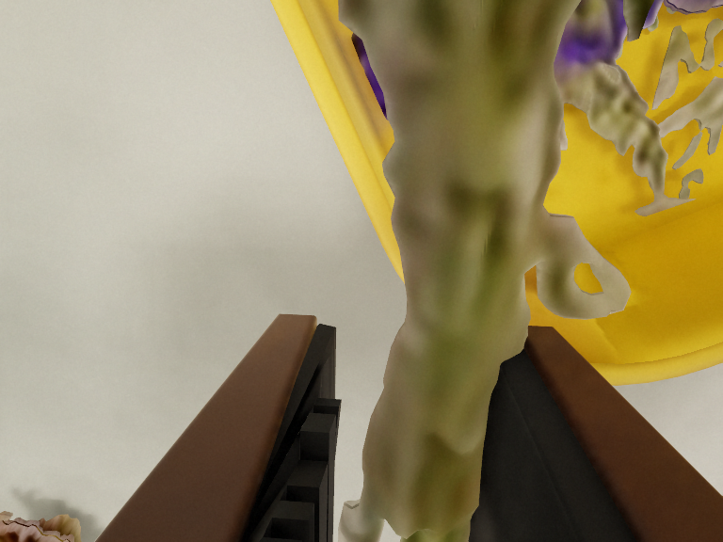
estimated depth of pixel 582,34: 124 millimetres.
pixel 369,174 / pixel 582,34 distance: 64 millimetres.
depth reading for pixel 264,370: 46 millimetres.
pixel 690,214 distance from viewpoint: 152 millimetres.
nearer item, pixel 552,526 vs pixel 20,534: Pixel 552,526.
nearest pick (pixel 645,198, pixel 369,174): Pixel 369,174.
